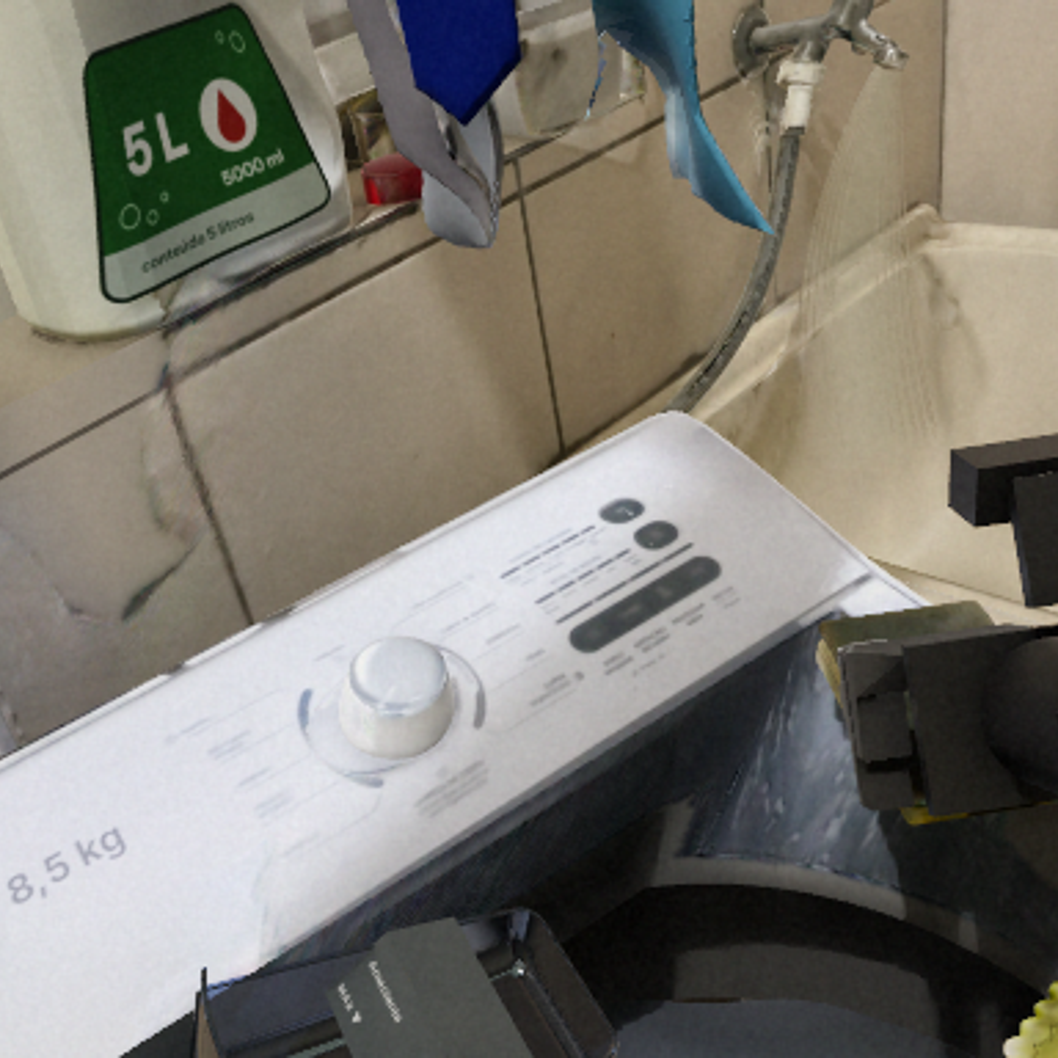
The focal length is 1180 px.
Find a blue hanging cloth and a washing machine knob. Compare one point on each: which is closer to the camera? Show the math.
Blue hanging cloth: pixel (712, 180), depth ≈ 42.5 cm
Washing machine knob: pixel (384, 692), depth ≈ 56.9 cm
Comparison: 42.5 < 56.9
Closer: blue hanging cloth
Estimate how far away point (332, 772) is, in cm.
57.5
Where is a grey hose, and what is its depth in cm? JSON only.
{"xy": [781, 166], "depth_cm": 94.4}
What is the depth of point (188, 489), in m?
0.701
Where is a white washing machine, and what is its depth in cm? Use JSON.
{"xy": [566, 596], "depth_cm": 63.9}
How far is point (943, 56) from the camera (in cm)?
117.6
